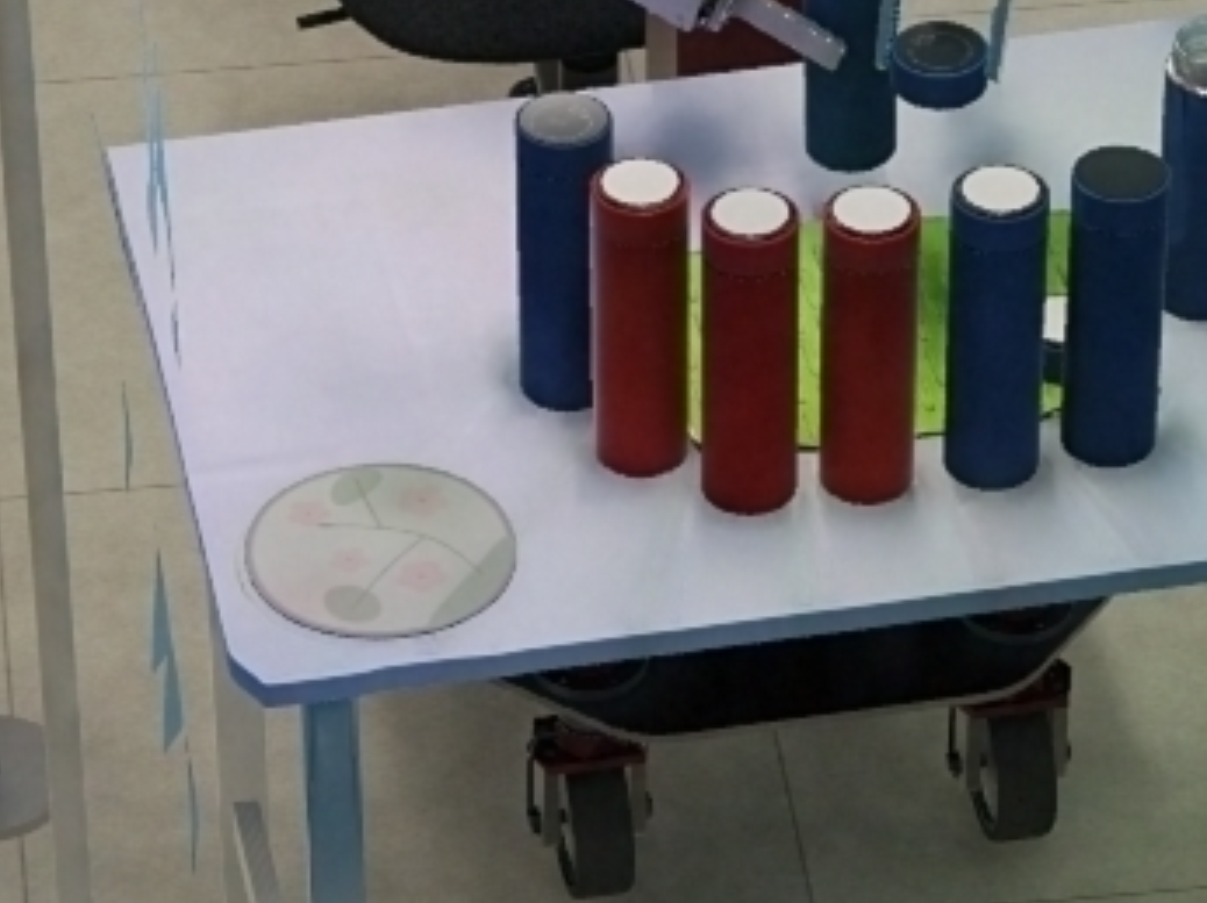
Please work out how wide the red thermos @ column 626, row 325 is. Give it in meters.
The physical width of the red thermos @ column 626, row 325 comes out to 0.06 m.

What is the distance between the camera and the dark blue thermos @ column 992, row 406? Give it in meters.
The camera's distance to the dark blue thermos @ column 992, row 406 comes out to 4.30 m.

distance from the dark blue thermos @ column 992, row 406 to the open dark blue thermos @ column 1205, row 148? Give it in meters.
A straight line from the dark blue thermos @ column 992, row 406 to the open dark blue thermos @ column 1205, row 148 would be 0.24 m long.

